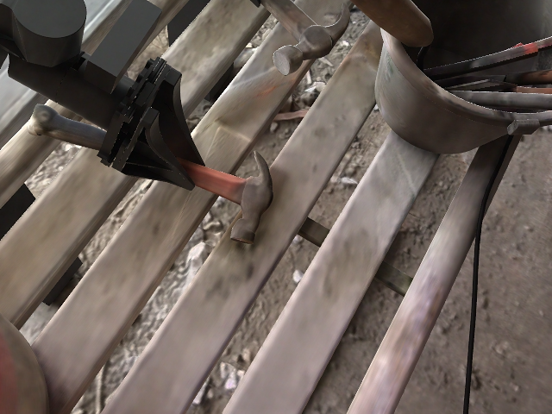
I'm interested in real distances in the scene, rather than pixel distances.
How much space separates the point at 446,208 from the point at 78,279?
3.622 ft

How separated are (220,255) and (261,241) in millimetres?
50

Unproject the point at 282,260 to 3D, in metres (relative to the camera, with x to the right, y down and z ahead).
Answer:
(0.018, 0.152, 1.574)

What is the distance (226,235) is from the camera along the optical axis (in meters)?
0.633

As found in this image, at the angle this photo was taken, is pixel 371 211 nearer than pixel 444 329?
Yes

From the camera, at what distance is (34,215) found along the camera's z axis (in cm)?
61.9

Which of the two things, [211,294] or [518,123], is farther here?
[211,294]

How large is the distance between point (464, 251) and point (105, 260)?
1.341 feet

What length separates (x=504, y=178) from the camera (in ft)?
5.902

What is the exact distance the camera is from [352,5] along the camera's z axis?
0.797 m

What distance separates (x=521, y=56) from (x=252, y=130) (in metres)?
0.316

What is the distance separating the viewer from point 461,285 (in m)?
1.646

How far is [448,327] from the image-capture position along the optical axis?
62.25 inches

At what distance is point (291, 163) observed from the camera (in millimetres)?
679

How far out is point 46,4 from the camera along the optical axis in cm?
45.1

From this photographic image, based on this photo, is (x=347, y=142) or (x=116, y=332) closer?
(x=116, y=332)

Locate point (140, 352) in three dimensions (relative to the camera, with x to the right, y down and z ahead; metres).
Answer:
(-0.353, 0.378, 1.449)

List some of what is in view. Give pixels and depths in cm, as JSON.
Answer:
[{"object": "black power cord", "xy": [495, 173], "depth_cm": 68.7}]
